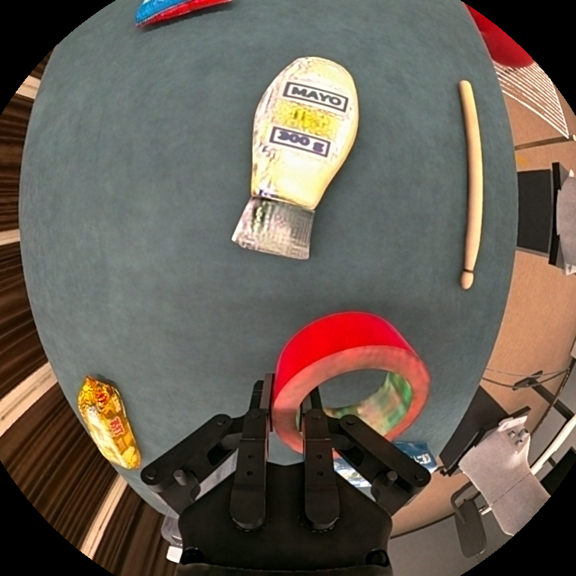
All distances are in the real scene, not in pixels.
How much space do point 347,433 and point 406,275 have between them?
154 millimetres

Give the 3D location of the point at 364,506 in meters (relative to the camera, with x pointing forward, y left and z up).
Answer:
(0.057, -0.029, -0.085)

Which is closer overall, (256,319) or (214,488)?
(214,488)

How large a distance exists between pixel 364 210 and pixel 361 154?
0.049 metres

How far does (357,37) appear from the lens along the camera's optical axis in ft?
0.417

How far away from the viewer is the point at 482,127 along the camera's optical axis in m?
0.150

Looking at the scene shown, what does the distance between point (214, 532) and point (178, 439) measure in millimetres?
284

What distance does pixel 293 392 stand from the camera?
0.115m

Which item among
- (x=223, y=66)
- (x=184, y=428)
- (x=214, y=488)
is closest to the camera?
(x=214, y=488)

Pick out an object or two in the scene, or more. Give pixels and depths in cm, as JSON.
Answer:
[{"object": "cream mayonnaise bottle", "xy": [312, 95], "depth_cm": 11.8}, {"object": "yellow cracker pack", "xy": [108, 434], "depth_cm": 20.5}, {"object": "red tape roll", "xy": [298, 364], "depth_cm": 11.8}, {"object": "drumstick", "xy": [473, 168], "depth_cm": 15.5}]

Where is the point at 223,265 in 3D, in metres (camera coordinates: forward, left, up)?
(0.193, 0.055, 0.019)

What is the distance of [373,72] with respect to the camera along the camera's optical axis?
14.1cm

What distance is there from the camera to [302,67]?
0.107 meters

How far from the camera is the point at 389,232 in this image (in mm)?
186

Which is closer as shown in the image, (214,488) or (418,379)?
(214,488)

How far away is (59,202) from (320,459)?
0.348 m

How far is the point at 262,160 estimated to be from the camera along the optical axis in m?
0.132

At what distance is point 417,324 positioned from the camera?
0.694 feet
